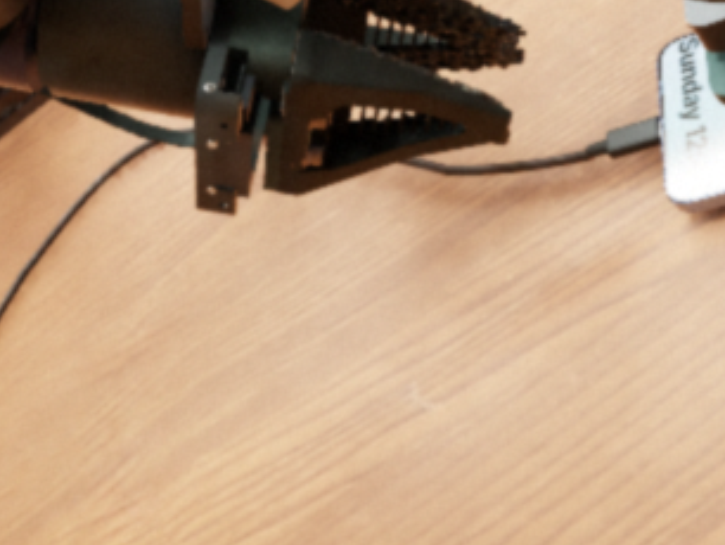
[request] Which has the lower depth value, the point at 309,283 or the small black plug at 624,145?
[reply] the small black plug at 624,145
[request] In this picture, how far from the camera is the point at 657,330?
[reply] 413 millimeters
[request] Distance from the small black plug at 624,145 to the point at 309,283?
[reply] 157 millimeters
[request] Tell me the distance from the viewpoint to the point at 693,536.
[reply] 371 millimeters
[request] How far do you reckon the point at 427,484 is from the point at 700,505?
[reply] 104 millimeters
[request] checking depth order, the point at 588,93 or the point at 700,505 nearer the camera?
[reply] the point at 700,505
